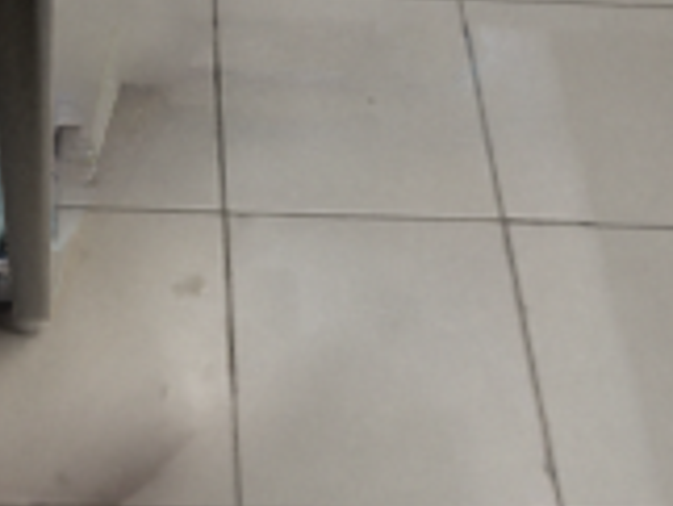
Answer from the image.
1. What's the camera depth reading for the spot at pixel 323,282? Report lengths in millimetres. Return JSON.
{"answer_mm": 1019}
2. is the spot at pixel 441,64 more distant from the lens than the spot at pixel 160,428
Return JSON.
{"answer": true}
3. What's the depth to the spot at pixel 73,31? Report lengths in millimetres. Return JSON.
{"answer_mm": 1061}
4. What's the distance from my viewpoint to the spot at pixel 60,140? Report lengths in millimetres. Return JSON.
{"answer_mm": 1002}
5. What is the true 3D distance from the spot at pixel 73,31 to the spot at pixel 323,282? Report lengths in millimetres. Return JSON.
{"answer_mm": 406}
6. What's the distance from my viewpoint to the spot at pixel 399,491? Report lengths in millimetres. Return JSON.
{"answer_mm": 954}
